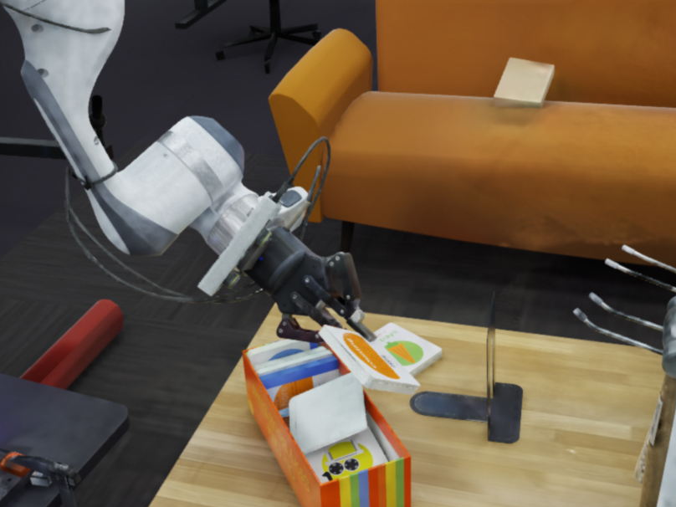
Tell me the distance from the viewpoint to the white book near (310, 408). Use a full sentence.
The white book near (310, 408) has a depth from the camera of 108.3 cm.
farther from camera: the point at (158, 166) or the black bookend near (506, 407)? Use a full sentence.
From the camera's viewpoint, the farther of the point at (158, 166) and the black bookend near (506, 407) is the black bookend near (506, 407).
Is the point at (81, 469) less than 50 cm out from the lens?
no
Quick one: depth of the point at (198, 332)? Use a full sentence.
Looking through the camera, the point at (198, 332) is about 265.6 cm away.
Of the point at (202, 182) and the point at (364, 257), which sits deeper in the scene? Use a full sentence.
Out of the point at (202, 182) and the point at (364, 257), the one further from the camera is the point at (364, 257).
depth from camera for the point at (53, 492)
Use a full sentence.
From the lens, the point at (53, 492) is about 108.5 cm away.
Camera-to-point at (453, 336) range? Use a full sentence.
From the viewpoint of this photo, the point at (453, 336) is 132.4 cm away.
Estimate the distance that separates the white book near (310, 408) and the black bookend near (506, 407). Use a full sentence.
The direct distance between the white book near (310, 408) and the black bookend near (506, 407) works out to 27.1 cm.
